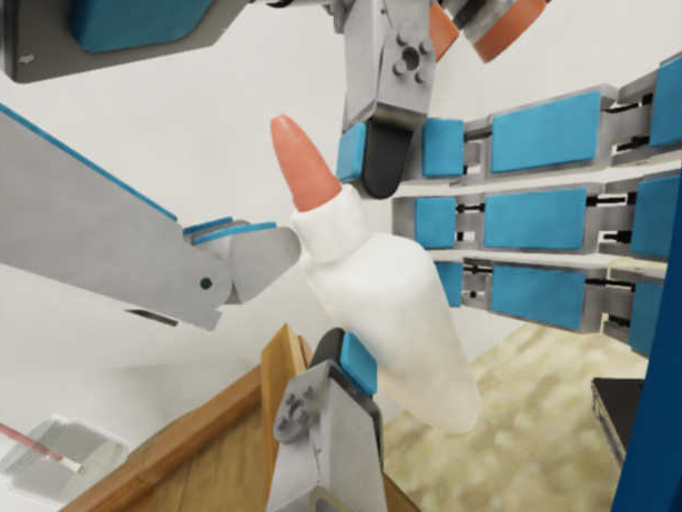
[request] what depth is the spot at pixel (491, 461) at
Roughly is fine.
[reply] Along the camera's viewing axis, the spot at pixel (491, 461) is 71cm out.
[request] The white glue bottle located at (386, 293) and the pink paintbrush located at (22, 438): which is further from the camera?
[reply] Ranking the white glue bottle located at (386, 293) and the pink paintbrush located at (22, 438) by depth, the farther comes out as the pink paintbrush.
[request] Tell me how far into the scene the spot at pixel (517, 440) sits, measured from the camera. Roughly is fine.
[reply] In this image, the depth of the spot at pixel (517, 440) is roughly 72cm.
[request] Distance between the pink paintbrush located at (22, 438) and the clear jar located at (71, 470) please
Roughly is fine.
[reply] The straight-line distance between the pink paintbrush located at (22, 438) and the clear jar located at (71, 470) is 6cm.
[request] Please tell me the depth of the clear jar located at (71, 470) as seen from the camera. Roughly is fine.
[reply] The clear jar located at (71, 470) has a depth from the camera of 28cm.
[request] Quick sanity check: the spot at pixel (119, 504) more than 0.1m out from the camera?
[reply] Yes.
